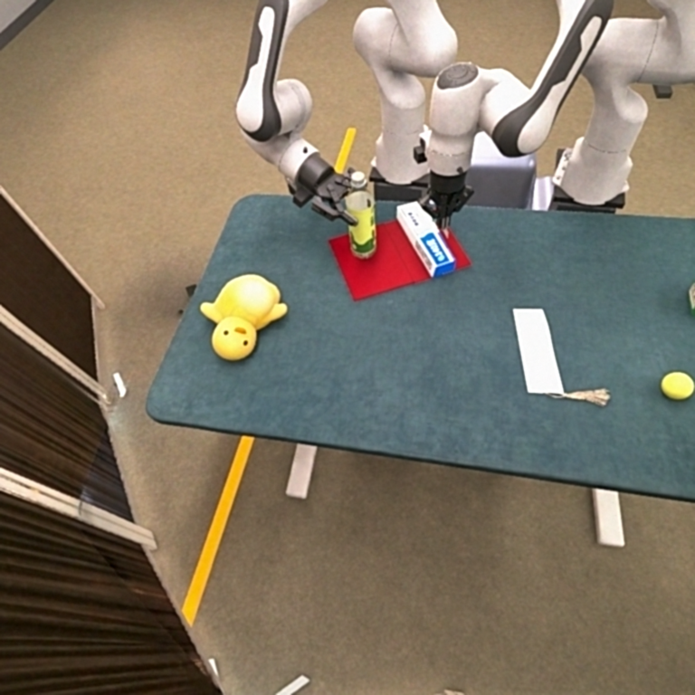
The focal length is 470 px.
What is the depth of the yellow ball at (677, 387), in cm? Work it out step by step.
True size ≈ 5.0 cm
Edge pixels: (677, 372), (677, 399)
Size in the image = 399 - 372 = 27 px
Distance = focal length × true size / size in the image = 470 × 5.0 / 27 = 87.0 cm
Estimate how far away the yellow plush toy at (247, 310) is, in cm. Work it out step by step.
True size ≈ 18.8 cm
Edge pixels: (212, 340), (275, 287)
Size in the image = √((275 - 212)² + (340 - 287)²) = 82 px
Distance = focal length × true size / size in the image = 470 × 18.8 / 82 = 107.8 cm
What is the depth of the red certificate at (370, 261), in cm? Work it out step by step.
True size ≈ 19.4 cm
Edge pixels: (341, 270), (414, 248)
Size in the image = √((414 - 341)² + (270 - 248)²) = 76 px
Distance = focal length × true size / size in the image = 470 × 19.4 / 76 = 120.0 cm
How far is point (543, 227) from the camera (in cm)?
118.4
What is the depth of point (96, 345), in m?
1.912
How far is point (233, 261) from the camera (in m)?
1.220
